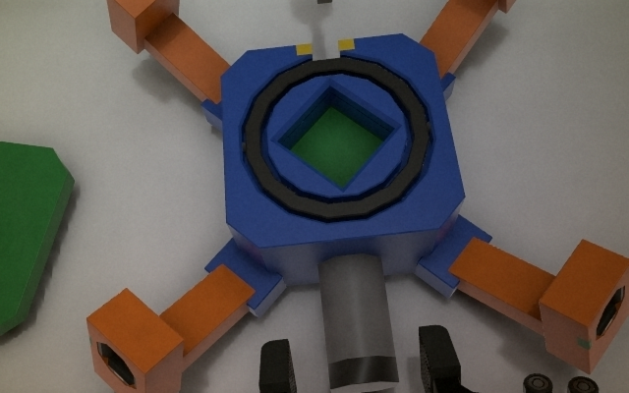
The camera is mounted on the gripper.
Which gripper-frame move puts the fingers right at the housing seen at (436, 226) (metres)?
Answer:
Right 0.024 metres, up 0.033 metres and forward 0.014 metres
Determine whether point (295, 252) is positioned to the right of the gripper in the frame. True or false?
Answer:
False
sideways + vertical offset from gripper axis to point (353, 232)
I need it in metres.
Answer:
Left 0.000 metres and up 0.031 metres
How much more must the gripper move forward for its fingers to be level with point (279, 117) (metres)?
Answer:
0.046 metres
